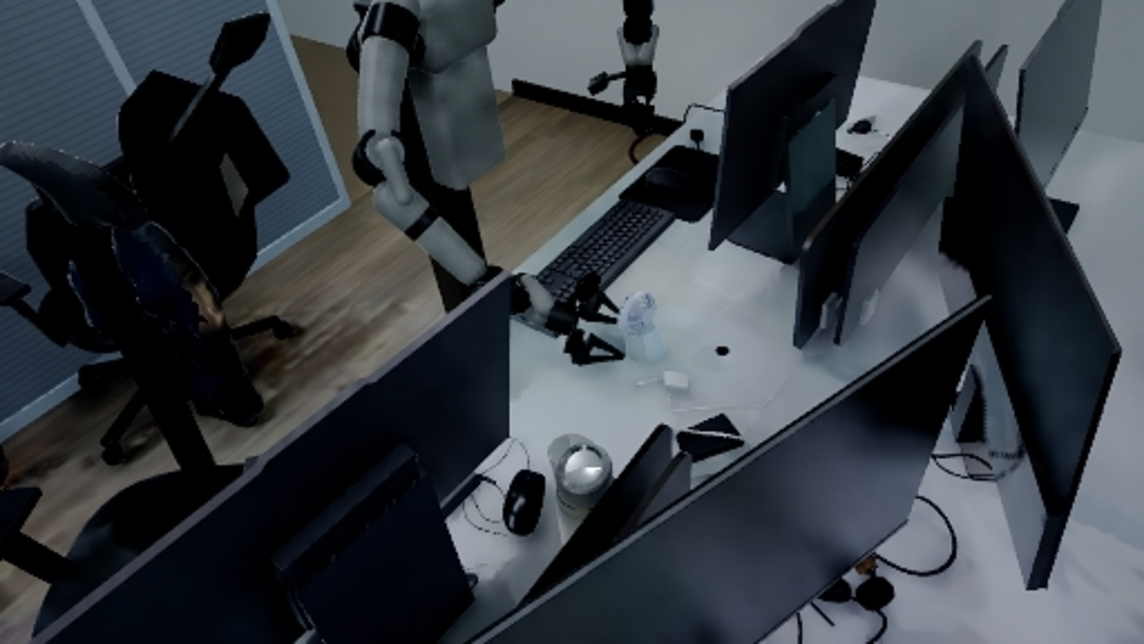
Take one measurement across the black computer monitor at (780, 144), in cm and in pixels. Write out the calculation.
Physical size ~ 46.2 cm
Edge pixels: (759, 252), (806, 20)
Size in pixels = sqrt((806 - 759)**2 + (252 - 20)**2) = 237 px
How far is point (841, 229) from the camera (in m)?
1.288
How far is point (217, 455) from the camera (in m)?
2.347
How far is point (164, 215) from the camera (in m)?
1.957
